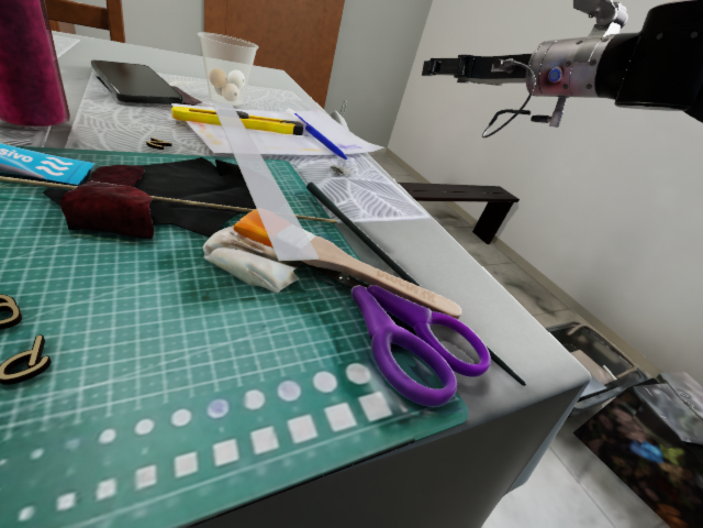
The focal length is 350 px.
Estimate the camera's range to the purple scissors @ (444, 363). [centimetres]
Depth: 18.3 cm.
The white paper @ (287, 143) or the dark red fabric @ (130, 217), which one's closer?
The closer one is the dark red fabric.
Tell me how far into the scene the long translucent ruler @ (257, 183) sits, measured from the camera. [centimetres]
I'd say 27.2 cm.
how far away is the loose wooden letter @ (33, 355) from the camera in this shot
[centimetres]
Depth: 13.7 cm.
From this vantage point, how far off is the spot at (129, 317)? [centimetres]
I'd say 16.8 cm.
